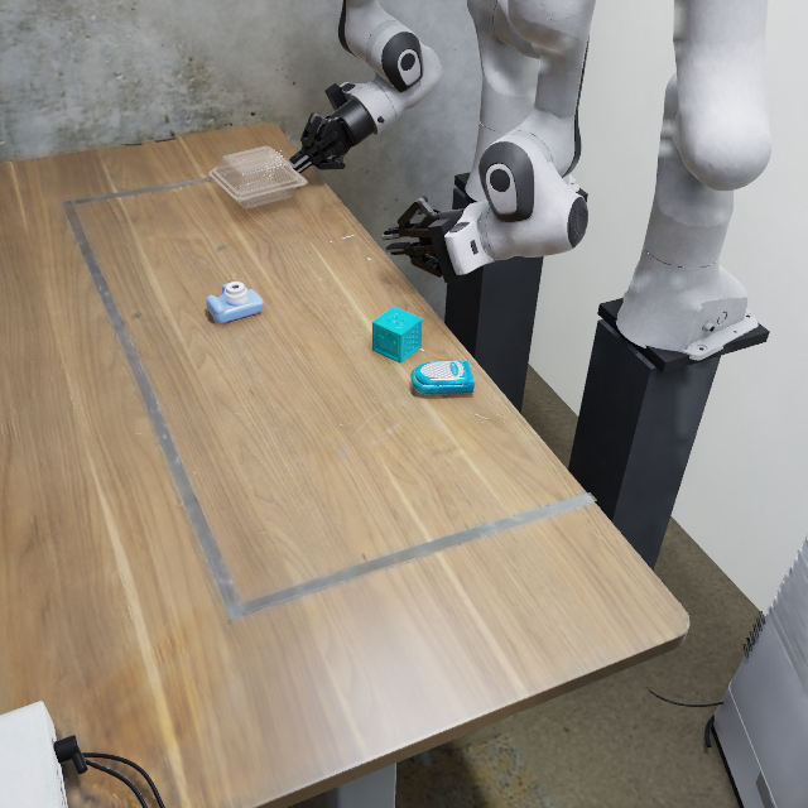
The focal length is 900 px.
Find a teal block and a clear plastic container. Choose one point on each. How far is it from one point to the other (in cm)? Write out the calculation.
Teal block: pixel (395, 326), depth ≈ 133.0 cm
Clear plastic container: pixel (249, 171), depth ≈ 163.1 cm
Gap in the image plane ≈ 40.7 cm
Depth gap = 163.1 - 133.0 = 30.1 cm
Straight-line distance = √(gap in the image plane² + depth gap²) = √(40.7² + 30.1²) = 50.6 cm
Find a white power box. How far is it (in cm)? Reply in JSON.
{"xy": [25, 787], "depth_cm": 78.9}
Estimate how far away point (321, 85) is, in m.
2.02
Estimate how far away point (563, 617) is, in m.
1.00
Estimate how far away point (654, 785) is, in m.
1.76
